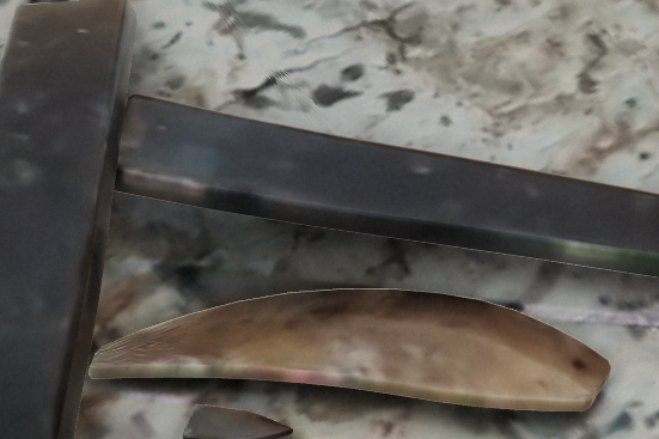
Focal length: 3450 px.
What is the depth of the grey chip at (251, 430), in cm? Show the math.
True size ≈ 4.0 cm
Opposite edges: (186, 422), (289, 435)
Size in the image = √((289 − 186)² + (435 − 422)²) = 104 px
Depth = focal length × true size / size in the image = 3450 × 4.0 / 104 = 132.7 cm
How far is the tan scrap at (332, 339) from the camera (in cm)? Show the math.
True size ≈ 17.9 cm
Opposite edges: (149, 326), (608, 360)
Size in the image = √((608 − 149)² + (360 − 326)²) = 460 px
Depth = focal length × true size / size in the image = 3450 × 17.9 / 460 = 134.2 cm
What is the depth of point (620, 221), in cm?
135.2
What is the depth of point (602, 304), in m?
1.363
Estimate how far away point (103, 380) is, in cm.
134.4
